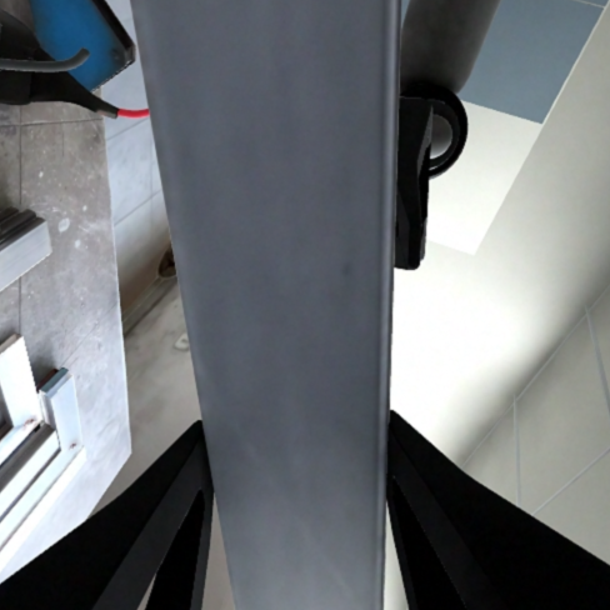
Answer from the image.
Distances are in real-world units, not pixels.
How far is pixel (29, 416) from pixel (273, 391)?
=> 22.8 inches
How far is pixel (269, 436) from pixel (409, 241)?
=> 2.6 inches
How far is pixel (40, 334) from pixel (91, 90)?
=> 11.3 inches
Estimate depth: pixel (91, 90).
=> 15.5 inches
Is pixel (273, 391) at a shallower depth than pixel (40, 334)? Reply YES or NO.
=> YES
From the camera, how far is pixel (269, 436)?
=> 4.0 inches
